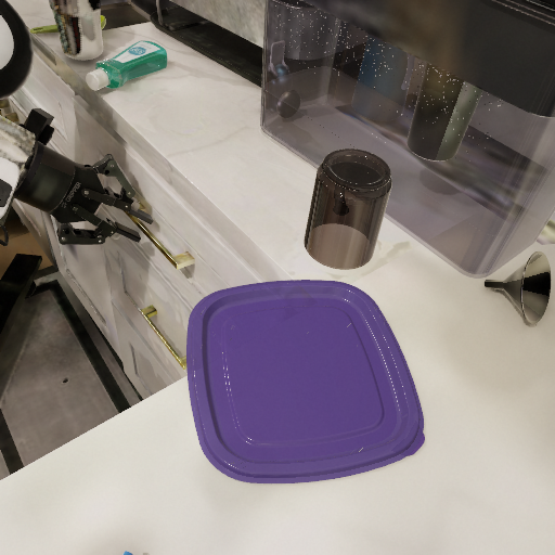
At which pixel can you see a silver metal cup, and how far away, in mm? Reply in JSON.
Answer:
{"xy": [77, 14], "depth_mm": 718}

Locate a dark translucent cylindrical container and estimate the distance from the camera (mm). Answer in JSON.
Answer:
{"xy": [355, 177], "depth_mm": 463}

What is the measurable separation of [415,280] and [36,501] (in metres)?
0.365

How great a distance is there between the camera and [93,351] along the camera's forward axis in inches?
60.33

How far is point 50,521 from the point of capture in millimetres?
331

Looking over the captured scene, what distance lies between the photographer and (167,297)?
849 mm

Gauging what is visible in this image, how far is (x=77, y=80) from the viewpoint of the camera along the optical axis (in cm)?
75.3

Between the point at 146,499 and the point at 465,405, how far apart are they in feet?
0.817

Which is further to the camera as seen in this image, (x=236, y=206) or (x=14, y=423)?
(x=14, y=423)

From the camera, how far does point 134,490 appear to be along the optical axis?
0.349m

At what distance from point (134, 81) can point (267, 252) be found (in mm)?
384

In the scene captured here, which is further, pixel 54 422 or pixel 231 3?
pixel 54 422

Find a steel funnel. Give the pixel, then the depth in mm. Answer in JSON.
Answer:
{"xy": [530, 286], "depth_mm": 500}

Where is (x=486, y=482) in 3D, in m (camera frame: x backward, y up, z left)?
(-0.375, -0.146, -0.148)

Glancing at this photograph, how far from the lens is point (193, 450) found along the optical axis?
37.2 cm

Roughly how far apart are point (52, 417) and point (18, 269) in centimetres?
45.2

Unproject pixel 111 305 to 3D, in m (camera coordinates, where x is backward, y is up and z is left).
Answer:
(-1.194, -0.062, 0.376)

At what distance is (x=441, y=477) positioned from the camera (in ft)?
1.229

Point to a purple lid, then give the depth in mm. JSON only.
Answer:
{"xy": [300, 373], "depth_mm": 421}

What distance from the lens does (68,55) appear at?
0.765 meters

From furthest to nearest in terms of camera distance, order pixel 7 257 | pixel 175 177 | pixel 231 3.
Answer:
1. pixel 7 257
2. pixel 231 3
3. pixel 175 177

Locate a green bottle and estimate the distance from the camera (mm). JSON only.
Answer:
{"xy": [149, 63], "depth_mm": 742}
